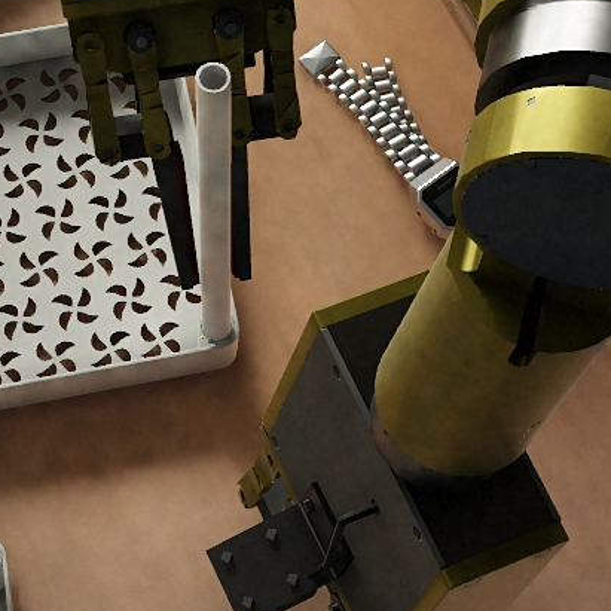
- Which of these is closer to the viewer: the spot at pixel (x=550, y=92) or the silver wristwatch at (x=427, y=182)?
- The spot at pixel (x=550, y=92).
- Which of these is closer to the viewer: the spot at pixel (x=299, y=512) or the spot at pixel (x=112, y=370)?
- The spot at pixel (x=299, y=512).
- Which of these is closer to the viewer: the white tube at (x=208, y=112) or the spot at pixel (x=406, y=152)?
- The white tube at (x=208, y=112).
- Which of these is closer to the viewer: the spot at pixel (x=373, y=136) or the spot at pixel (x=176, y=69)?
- The spot at pixel (x=176, y=69).
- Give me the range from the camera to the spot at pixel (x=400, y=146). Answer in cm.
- Approximately 107.9 cm.
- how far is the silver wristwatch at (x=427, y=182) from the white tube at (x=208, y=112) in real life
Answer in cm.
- Approximately 25.9 cm.
